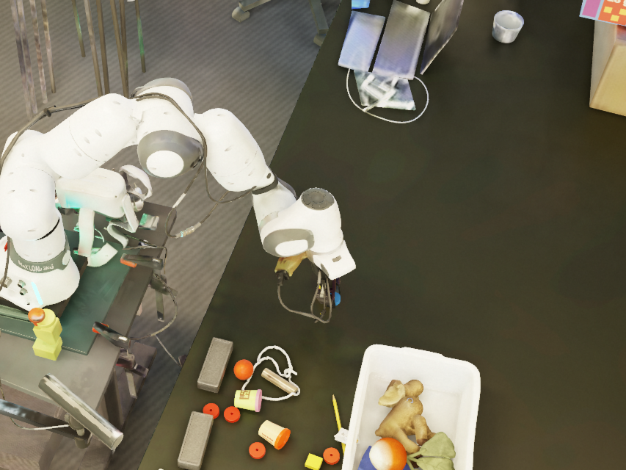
Question: Less than 100 centimetres between the lens and the white cylindrical container at column 503, row 29?
Answer: nope

Question: How far from the camera would you say the spot at column 362, row 404 is?
Answer: around 232 centimetres

Question: At what distance from the camera does the laptop at column 402, row 29 appear?
Answer: around 315 centimetres

Question: Quick one: depth of the virtual reality headset at column 86, row 200?
Answer: around 230 centimetres

Question: closest to cam between the spot at column 531, row 20 and the radish toy at column 439, row 443?
Answer: the radish toy at column 439, row 443

Question: is the spot at column 539, row 65 nearer to camera compared to the spot at column 280, row 420
Answer: nope

Question: Is the spot at column 146, row 85 further away from the camera than the spot at column 231, row 303?
Answer: nope

Question: Depth-wise, which is further back, the spot at column 607, row 185 or the brown plush toy at column 405, row 419?
Answer: the spot at column 607, row 185

